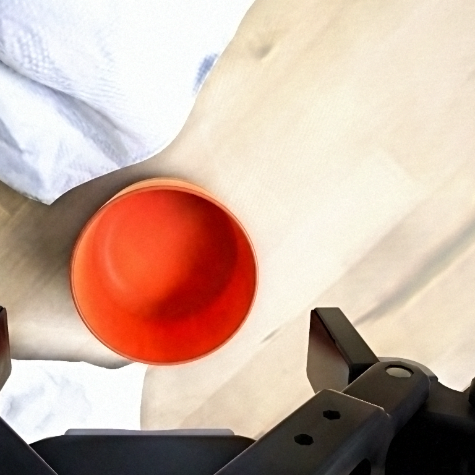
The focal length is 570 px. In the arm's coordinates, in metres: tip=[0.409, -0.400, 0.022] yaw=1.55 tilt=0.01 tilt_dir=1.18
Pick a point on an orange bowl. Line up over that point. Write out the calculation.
Orange bowl: pixel (181, 285)
Where the gripper would land: (163, 245)
Offset right in the picture ≈ 0.008 m
Offset up in the picture ≈ -0.020 m
Picture right, in the arm's axes = (cos(yaw), sin(yaw)) = (cos(1.55), sin(1.55)) = (0.021, 1.000)
Picture up, in the arm's axes = (-sin(yaw), cos(yaw)) = (-1.000, 0.021)
Move = offset right × picture right + offset up × picture up = 0.008 × (0.021, 1.000) + (-0.020) × (-1.000, 0.021) = (0.020, 0.008) m
New position = tip + move = (0.409, -0.400) + (0.020, 0.008) = (0.429, -0.392) m
Distance to move = √(0.020² + 0.008²) = 0.022 m
Lined up to begin with (within 0.02 m)? 0.022 ≥ 0.02, so no
